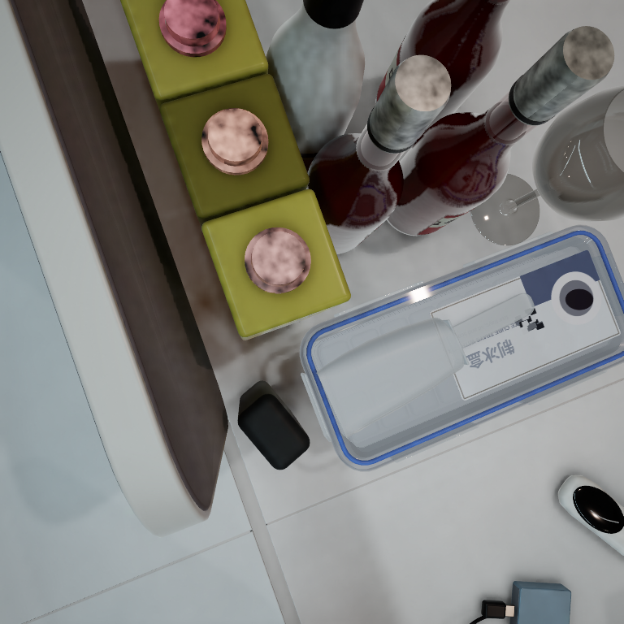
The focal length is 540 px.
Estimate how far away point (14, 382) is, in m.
0.511
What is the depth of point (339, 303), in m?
0.315
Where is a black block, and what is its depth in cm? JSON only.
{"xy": [275, 442], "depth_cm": 38.2}
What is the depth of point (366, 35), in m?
0.576
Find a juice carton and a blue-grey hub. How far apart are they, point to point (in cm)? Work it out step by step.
Juice carton: at (280, 238), depth ≈ 29.8 cm
Blue-grey hub: at (529, 594), depth ≈ 54.3 cm
Gap across the image ≈ 40.5 cm
Depth gap = 54.3 - 29.8 = 24.5 cm
Distance = √(gap across the image² + depth gap²) = √(40.5² + 24.5²) = 47.3 cm
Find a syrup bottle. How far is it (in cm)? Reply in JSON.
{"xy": [350, 173], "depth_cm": 37.8}
